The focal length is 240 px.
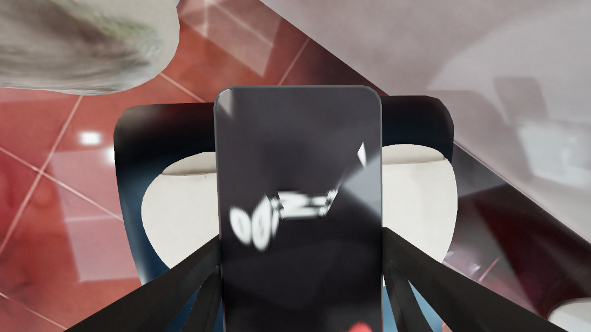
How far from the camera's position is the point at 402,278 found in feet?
0.315

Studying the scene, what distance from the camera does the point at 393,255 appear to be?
9.4 cm

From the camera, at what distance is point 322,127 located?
3.98 inches

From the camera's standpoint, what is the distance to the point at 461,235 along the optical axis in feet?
2.210

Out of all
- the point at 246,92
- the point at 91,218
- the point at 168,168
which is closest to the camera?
the point at 246,92

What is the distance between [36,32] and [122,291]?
0.847m

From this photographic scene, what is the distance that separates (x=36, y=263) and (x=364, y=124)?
103.1 cm

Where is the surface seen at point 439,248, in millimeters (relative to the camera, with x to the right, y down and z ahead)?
(144, 82, 233)

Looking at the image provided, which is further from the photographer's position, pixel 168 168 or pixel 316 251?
pixel 168 168

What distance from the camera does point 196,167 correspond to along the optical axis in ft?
0.860

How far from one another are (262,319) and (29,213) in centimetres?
93.0

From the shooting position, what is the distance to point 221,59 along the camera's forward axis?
61.0 centimetres

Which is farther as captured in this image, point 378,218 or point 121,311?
point 378,218

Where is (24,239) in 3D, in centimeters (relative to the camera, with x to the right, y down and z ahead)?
(-76.4, 20.8, 70.4)

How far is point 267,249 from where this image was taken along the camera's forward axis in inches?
4.06

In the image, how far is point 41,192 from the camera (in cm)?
68.0

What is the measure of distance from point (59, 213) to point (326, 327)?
2.912ft
